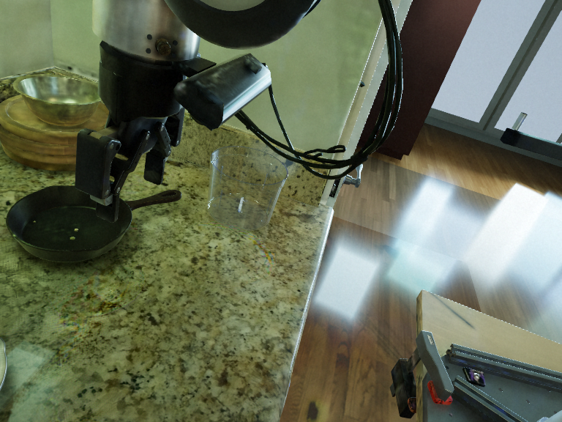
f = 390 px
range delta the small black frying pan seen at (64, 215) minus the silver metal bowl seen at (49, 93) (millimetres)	-118
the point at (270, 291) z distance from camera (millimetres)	577
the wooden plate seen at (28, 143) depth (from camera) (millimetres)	640
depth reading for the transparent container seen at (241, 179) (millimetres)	752
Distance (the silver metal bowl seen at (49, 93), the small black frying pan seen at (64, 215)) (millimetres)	268
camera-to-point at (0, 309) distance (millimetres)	446
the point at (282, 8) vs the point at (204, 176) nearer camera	point at (282, 8)
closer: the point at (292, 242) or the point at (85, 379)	point at (85, 379)
